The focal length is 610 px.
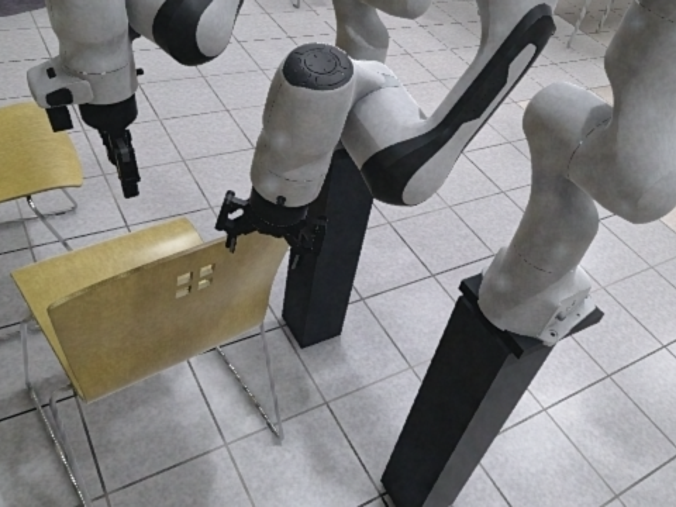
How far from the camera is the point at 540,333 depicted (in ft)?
3.259

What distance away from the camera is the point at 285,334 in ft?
6.180

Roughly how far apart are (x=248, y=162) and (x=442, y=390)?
5.034 ft

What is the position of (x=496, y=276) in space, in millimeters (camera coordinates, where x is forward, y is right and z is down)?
(1006, 267, 39)

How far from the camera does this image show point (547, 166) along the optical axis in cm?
85.1

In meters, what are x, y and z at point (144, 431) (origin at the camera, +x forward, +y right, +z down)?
(1.595, -0.501, 0.462)

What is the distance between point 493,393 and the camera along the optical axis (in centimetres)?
110.2

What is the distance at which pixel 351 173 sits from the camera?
1.421 meters

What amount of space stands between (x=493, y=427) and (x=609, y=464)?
0.687 meters

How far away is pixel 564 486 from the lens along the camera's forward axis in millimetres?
1645

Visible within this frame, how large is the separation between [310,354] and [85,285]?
73.0 centimetres

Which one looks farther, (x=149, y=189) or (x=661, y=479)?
(x=149, y=189)

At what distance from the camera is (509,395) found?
1.158m

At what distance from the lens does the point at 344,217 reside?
4.982ft

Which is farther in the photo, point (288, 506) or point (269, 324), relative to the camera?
point (269, 324)

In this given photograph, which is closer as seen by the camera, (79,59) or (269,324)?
(79,59)

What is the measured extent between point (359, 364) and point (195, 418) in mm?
504
